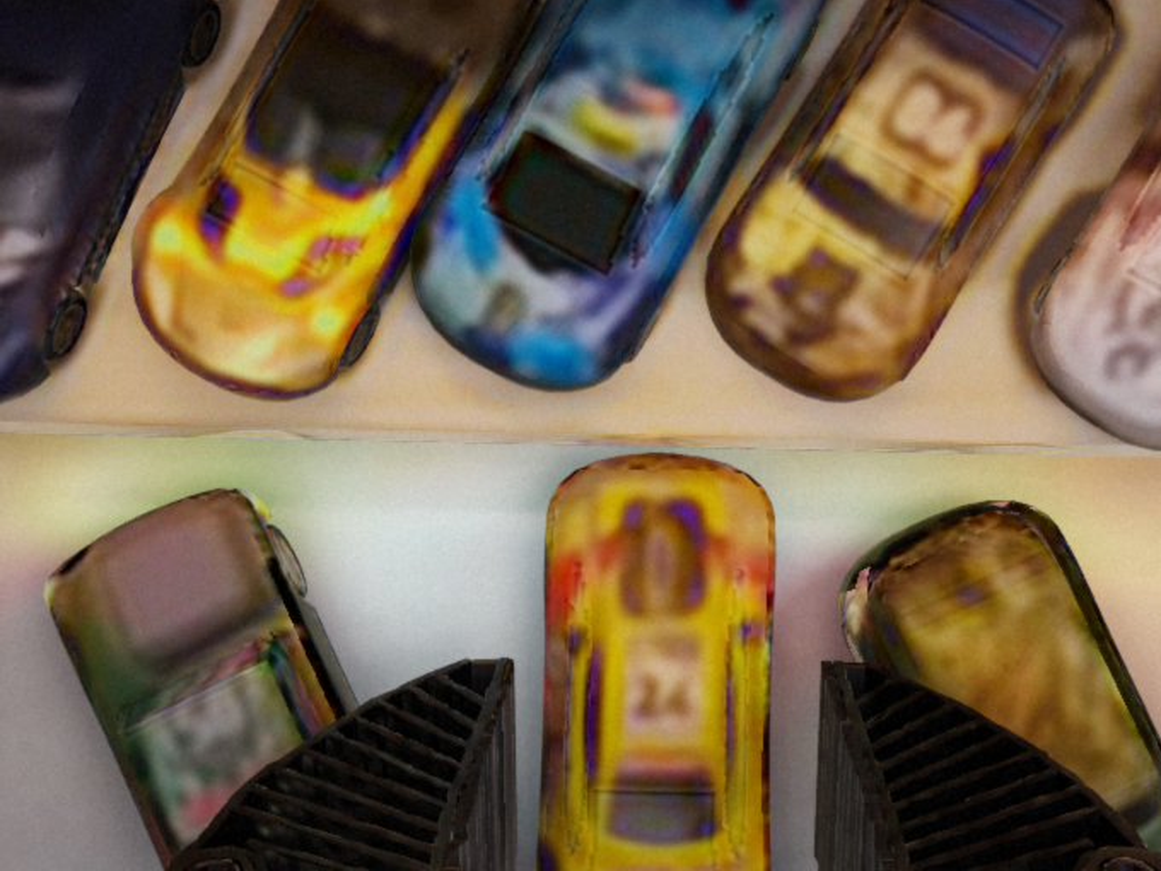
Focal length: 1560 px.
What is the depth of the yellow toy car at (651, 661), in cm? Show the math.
Physical span: about 2.9 cm
Edge pixels: (544, 660), (771, 664)
Span in the image = sqrt((771 - 544)^2 + (664 - 660)^2) = 227 px
Depth = focal length * physical span / span in the image = 1560 * 2.9 / 227 = 19.9 cm
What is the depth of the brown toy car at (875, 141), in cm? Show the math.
Physical span: about 2.9 cm
Edge pixels: (805, 97), (1002, 220)
Span in the image = sqrt((1002 - 805)^2 + (220 - 97)^2) = 232 px
Depth = focal length * physical span / span in the image = 1560 * 2.9 / 232 = 19.5 cm
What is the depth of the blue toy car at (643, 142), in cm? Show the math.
Physical span: about 3.2 cm
Edge pixels: (508, 67), (725, 187)
Span in the image = sqrt((725 - 508)^2 + (187 - 67)^2) = 248 px
Depth = focal length * physical span / span in the image = 1560 * 3.2 / 248 = 20.1 cm
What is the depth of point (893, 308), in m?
0.192
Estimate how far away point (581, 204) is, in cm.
19.1
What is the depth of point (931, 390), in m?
0.204
